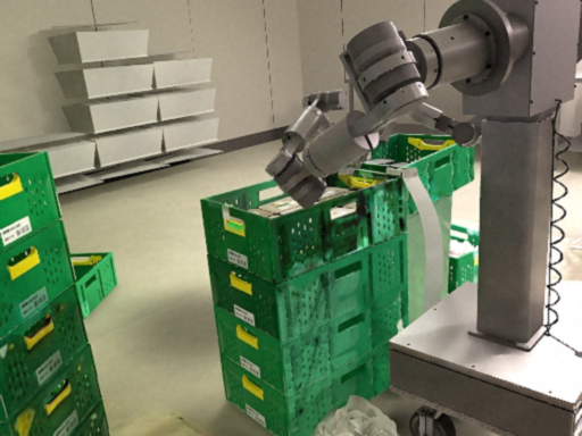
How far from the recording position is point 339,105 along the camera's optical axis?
163.7cm

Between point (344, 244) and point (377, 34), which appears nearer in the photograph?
point (377, 34)

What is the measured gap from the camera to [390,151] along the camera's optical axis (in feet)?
9.260

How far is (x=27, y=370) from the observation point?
5.106 ft

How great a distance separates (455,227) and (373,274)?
144.0cm

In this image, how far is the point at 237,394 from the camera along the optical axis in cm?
213.5

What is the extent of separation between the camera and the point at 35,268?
5.215 feet

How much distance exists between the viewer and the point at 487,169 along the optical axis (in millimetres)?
1565

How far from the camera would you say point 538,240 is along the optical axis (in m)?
1.579

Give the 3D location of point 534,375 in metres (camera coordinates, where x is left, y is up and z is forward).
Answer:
(-0.637, -0.411, 1.511)

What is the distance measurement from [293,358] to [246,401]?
1.209 feet

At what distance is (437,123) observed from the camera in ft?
6.579

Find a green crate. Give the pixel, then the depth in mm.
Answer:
(22, 275), 1534 mm

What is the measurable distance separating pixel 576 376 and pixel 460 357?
291mm

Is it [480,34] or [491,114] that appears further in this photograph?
[491,114]

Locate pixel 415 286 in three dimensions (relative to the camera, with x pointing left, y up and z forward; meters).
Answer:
(-0.549, -0.304, 2.556)

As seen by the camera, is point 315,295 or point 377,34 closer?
point 377,34

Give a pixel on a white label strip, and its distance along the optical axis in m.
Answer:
[432,287], 2.084 m

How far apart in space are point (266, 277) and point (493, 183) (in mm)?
709
